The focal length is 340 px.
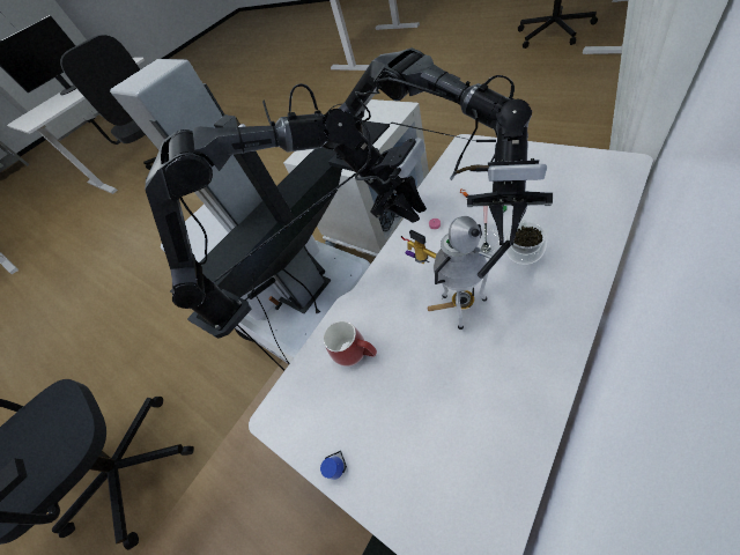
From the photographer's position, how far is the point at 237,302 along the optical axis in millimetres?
822

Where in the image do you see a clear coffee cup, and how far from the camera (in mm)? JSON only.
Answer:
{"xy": [525, 253], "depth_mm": 841}

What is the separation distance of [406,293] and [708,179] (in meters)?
0.64

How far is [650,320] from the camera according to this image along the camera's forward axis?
1.287 feet

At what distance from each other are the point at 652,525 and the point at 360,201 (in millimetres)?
1526

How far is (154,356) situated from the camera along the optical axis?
2026mm

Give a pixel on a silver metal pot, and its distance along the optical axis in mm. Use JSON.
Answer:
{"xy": [458, 267], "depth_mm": 680}

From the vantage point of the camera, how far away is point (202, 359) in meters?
1.93

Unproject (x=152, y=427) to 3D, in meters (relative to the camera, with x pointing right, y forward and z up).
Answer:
(-1.109, 1.752, -0.762)

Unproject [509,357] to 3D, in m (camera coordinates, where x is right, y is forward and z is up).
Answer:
(0.311, 0.768, -0.179)

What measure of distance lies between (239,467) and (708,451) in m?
1.71

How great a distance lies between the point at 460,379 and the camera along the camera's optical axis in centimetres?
76.7

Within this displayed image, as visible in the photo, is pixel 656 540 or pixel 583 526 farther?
pixel 583 526

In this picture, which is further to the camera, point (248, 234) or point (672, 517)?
point (248, 234)

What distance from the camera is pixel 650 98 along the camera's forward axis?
3.052ft

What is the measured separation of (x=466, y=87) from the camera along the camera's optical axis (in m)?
0.66

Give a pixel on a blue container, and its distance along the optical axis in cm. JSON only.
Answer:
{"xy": [330, 467], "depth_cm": 69.7}

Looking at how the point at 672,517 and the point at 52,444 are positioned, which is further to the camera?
the point at 52,444

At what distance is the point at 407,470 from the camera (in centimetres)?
69.0

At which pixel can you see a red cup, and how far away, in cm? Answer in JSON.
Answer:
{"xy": [354, 345], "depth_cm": 79.6}

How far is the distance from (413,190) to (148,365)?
79.45 inches
